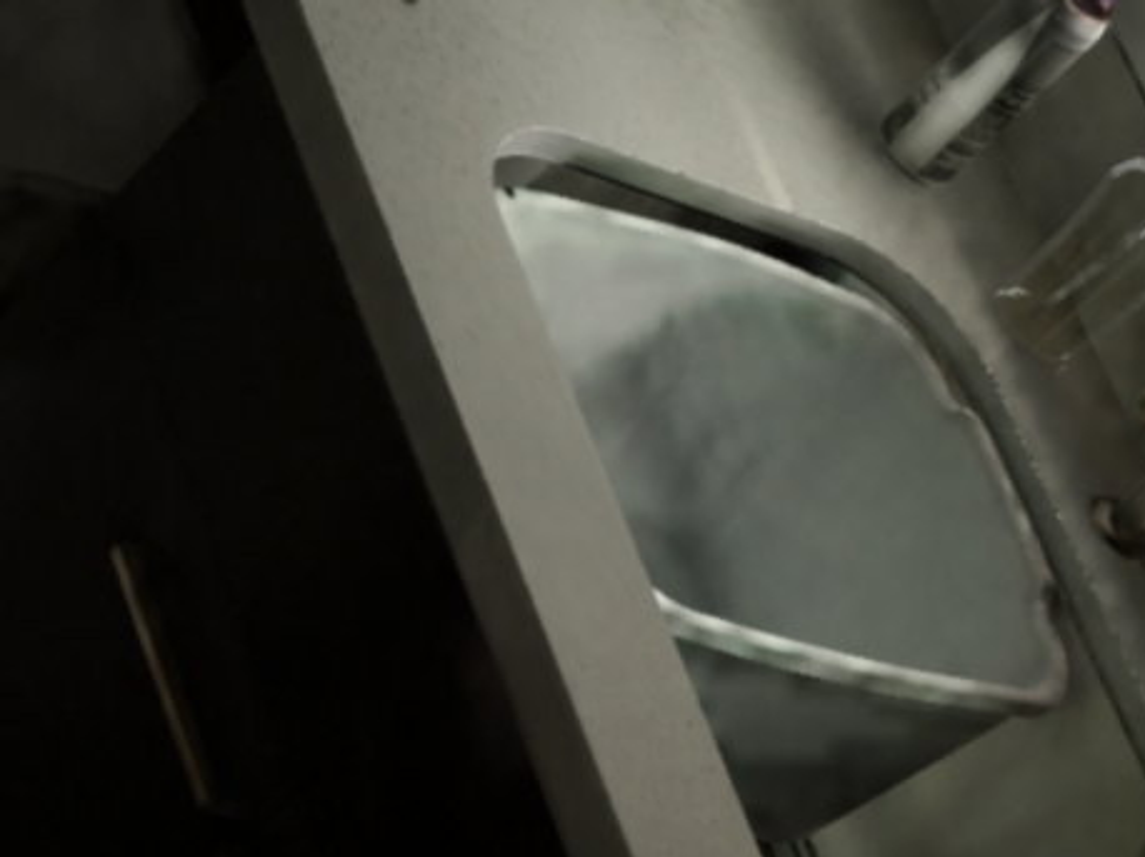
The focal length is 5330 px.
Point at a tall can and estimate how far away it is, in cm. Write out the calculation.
Location: (968, 111)
Edges: (960, 40), (1025, 107)
Apparent size = √((1025 − 960)² + (107 − 40)²) = 93 px
Actual size ≈ 5.6 cm
Distance from the camera = focal length × actual size ÷ apparent size = 5330 × 5.6 ÷ 93 = 320.9 cm
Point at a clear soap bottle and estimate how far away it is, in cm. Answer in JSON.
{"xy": [1126, 256], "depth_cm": 312.8}
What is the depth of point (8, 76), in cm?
326.5
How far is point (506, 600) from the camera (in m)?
2.641
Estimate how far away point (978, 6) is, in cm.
338.2
